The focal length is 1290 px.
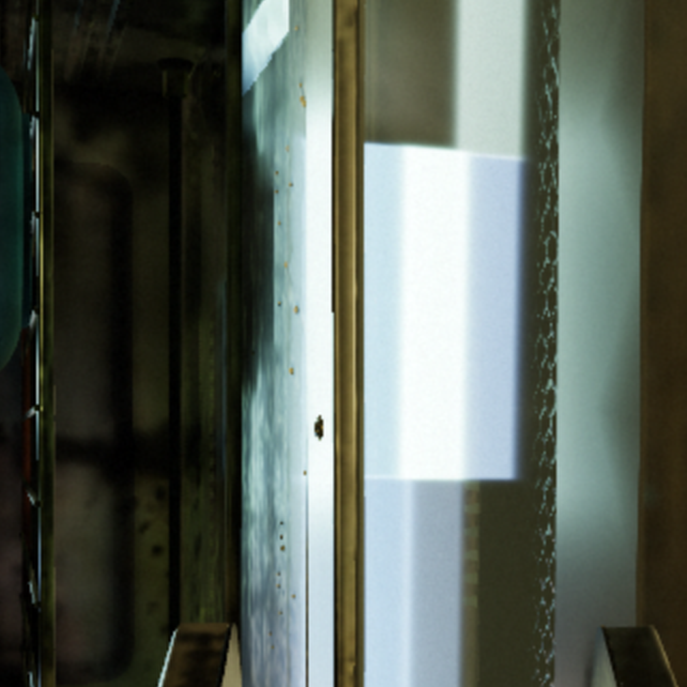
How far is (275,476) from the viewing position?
0.439 meters

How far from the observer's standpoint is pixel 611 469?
188mm

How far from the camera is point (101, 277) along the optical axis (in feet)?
2.079

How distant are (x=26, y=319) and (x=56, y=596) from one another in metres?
0.248

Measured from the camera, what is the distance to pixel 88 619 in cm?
61.9

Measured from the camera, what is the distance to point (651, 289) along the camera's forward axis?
18.2cm

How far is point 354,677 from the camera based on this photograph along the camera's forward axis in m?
0.335

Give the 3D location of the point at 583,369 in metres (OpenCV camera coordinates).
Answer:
(0.037, 0.004, 0.199)

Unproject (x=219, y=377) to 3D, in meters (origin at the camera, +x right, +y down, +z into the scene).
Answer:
(-0.053, 0.015, 0.552)

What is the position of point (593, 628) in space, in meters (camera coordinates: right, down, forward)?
(0.038, 0.043, 0.191)

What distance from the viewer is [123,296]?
24.84 inches

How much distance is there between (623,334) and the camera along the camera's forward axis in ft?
0.612

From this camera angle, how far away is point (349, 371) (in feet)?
1.117
